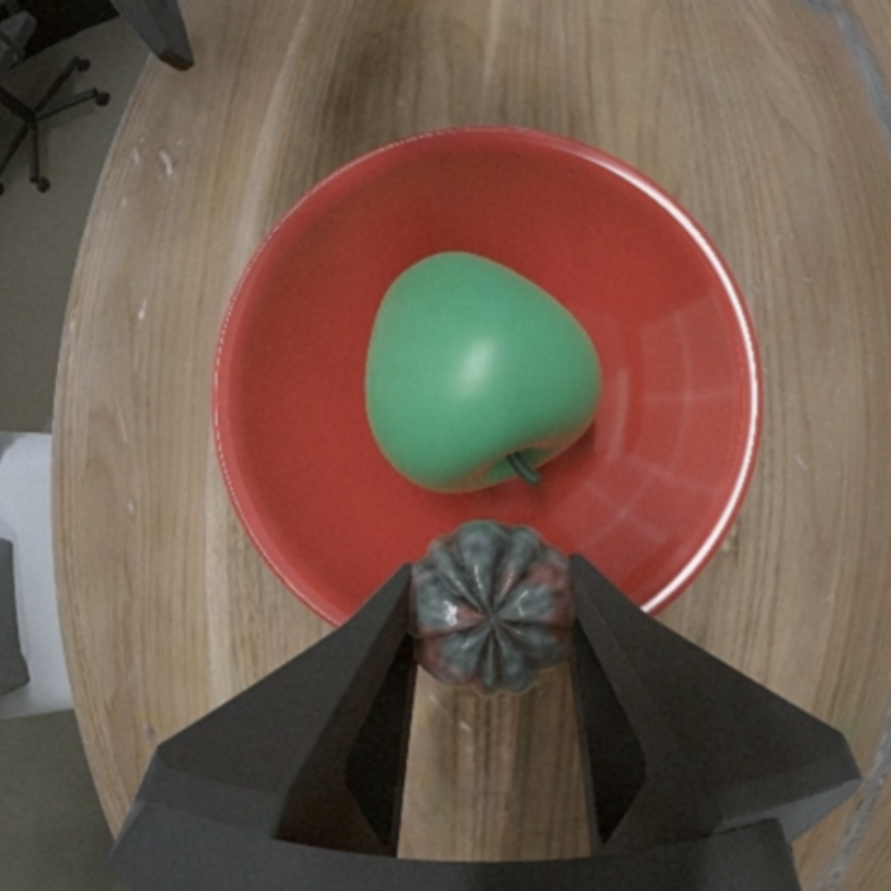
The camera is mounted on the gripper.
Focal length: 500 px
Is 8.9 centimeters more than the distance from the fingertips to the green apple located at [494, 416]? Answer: Yes
